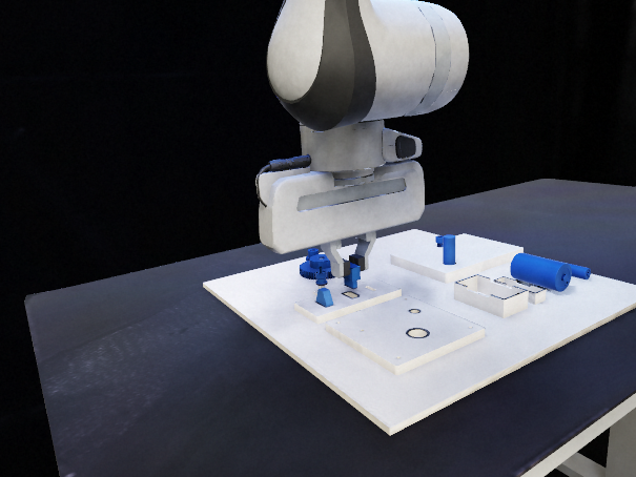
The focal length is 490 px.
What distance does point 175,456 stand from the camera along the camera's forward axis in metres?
0.343

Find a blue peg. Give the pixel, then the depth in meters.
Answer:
[447, 250], 0.620 meters

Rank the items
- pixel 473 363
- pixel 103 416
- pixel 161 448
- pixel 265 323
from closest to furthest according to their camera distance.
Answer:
pixel 161 448
pixel 103 416
pixel 473 363
pixel 265 323

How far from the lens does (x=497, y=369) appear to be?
410 mm

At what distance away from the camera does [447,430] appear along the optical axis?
0.350 meters

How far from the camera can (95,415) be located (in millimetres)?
396

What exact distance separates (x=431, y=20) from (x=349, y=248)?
42.7 cm

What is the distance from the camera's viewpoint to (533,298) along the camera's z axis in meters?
0.526

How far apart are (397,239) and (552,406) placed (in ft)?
1.489

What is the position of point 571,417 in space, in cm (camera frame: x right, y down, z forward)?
(18.2, 12.9, 35.4)

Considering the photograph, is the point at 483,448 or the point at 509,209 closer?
the point at 483,448

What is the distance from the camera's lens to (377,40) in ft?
1.137

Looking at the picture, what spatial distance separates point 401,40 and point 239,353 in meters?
0.315

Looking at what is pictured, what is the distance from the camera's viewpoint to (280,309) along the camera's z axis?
1.834 ft

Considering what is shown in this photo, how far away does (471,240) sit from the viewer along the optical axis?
2.370 ft

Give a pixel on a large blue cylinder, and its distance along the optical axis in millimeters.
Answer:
[526,270], 571 millimeters

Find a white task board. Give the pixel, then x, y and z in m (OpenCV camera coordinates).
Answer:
(372,348), at (0.049, 0.098, 0.440)

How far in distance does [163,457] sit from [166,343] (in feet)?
0.593

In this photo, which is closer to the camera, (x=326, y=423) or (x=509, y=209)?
(x=326, y=423)

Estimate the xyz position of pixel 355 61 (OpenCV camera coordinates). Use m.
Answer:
(0.026, -0.121, 0.334)
